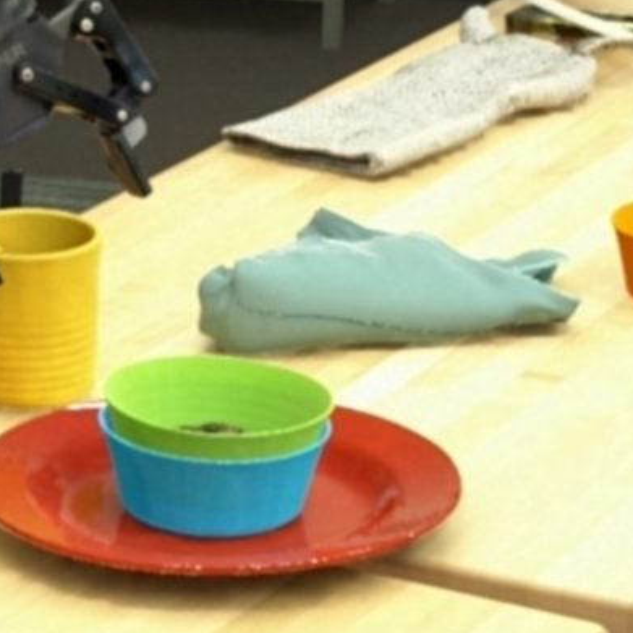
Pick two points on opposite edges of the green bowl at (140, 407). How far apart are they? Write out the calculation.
Actual size ≈ 12.1 cm
Opposite edges: (108, 407), (333, 407)
Size in the image = 333 - 108 = 225 px
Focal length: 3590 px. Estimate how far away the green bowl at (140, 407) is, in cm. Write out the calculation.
Depth = focal length * actual size / size in the image = 3590 * 12.1 / 225 = 193.1 cm
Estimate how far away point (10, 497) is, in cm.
187.4
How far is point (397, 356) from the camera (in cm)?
214.0
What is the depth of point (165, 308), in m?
2.233
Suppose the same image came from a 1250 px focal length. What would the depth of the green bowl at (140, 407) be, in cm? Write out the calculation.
Depth = focal length * actual size / size in the image = 1250 * 12.1 / 225 = 67.2 cm
